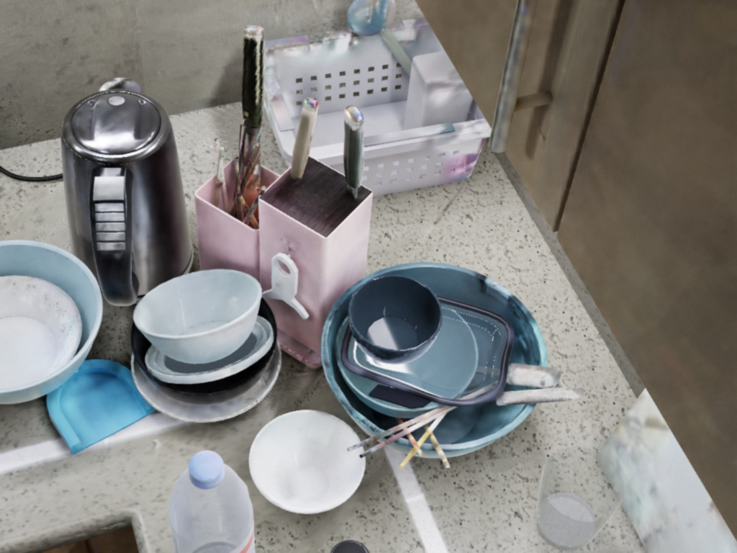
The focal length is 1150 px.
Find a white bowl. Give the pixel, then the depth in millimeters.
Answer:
(292, 459), 1329 millimeters

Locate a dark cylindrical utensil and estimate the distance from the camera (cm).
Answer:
[255, 60], 133.8 cm

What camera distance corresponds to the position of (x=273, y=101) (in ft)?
4.986

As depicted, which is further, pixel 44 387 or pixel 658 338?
pixel 44 387

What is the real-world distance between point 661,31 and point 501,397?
0.746 m

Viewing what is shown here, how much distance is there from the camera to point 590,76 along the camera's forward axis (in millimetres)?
696

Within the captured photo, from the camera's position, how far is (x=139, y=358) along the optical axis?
1.324 meters

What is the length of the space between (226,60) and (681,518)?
2.873 feet

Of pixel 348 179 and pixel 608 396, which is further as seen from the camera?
pixel 608 396

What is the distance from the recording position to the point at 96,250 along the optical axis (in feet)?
4.237

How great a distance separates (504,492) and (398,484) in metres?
0.124

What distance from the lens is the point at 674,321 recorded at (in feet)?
2.198

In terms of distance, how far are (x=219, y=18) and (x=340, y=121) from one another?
0.774 ft

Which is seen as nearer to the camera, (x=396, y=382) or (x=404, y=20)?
(x=396, y=382)

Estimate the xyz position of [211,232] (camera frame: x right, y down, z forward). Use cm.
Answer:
(-18.8, -5.3, 138.8)

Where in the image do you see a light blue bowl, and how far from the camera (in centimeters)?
(178, 309), 139.0 centimeters

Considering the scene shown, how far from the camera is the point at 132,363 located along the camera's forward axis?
1369 mm

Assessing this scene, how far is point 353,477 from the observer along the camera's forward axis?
4.217 feet

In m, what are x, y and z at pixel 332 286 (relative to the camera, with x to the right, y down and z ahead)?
(-0.041, 0.011, 1.338)

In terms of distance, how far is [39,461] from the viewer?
4.333 ft
